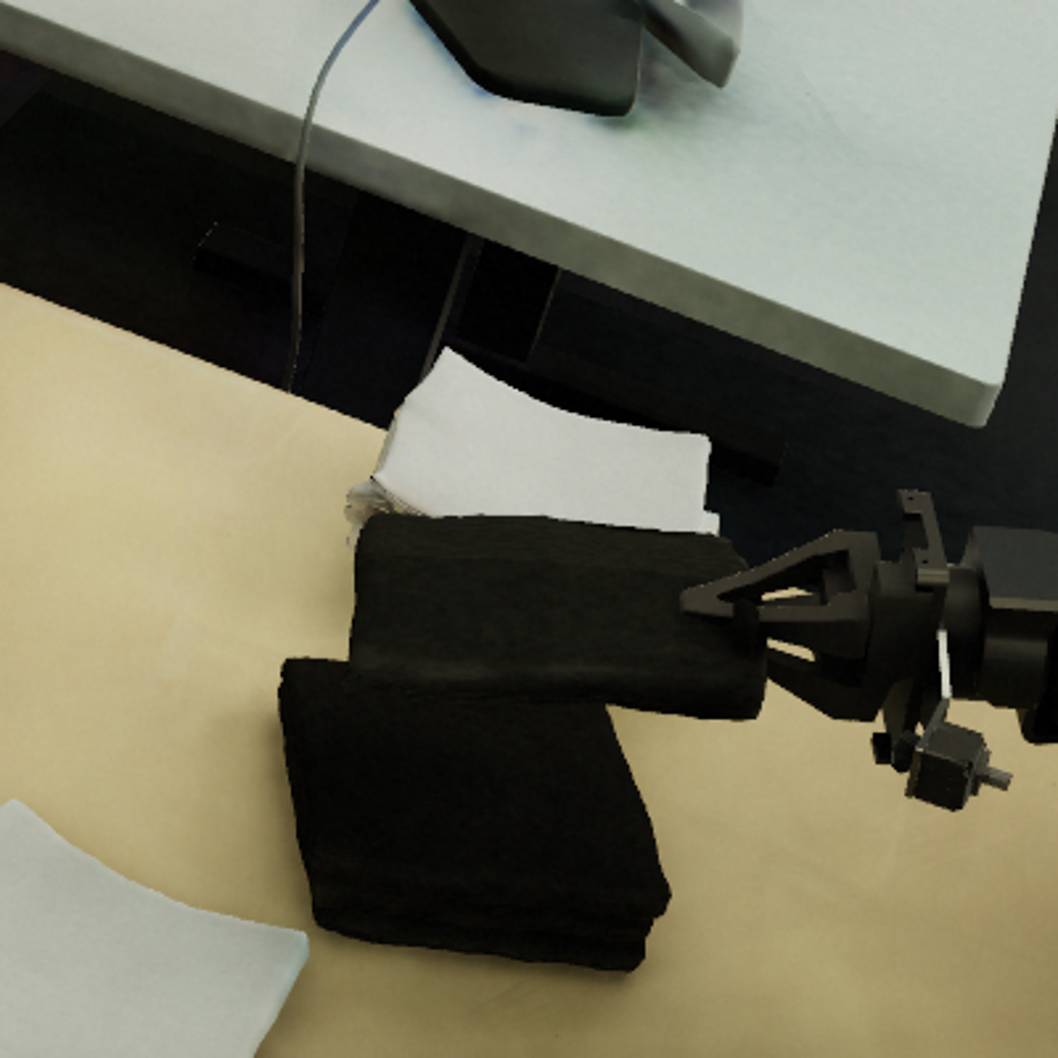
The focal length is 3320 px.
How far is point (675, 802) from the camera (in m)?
1.556
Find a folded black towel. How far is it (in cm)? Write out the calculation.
Pixel: (506, 638)
Opposite edges: (354, 601), (759, 626)
Apparent span = √((759 − 354)² + (626 − 601)²) = 406 px
Physical span ≈ 16.8 cm
Depth = focal length × physical span ÷ apparent span = 3320 × 16.8 ÷ 406 = 137.4 cm
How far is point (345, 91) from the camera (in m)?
1.988
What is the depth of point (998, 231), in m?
2.088
